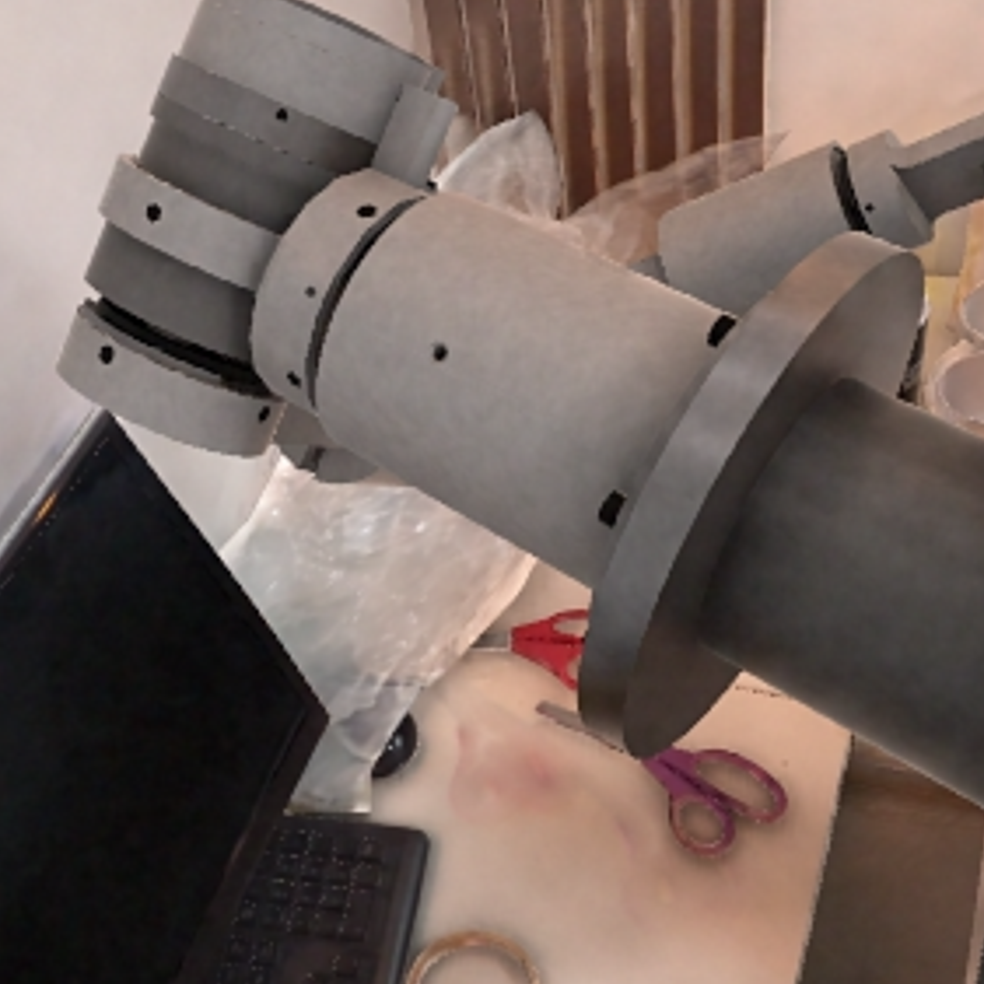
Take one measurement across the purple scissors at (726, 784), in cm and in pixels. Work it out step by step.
Real size ~ 7.1 cm
Edge pixels: (669, 813), (763, 767)
Size in the image = sqrt((763 - 669)**2 + (813 - 767)**2) = 105 px
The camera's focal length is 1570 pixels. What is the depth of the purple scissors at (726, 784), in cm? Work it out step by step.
Distance = focal length * real size / size in the image = 1570 * 7.1 / 105 = 106.2 cm
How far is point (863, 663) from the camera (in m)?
0.409
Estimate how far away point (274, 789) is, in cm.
101.1
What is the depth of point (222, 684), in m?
0.980
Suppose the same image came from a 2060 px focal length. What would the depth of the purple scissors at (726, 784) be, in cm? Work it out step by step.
Distance = focal length * real size / size in the image = 2060 * 7.1 / 105 = 139.3 cm
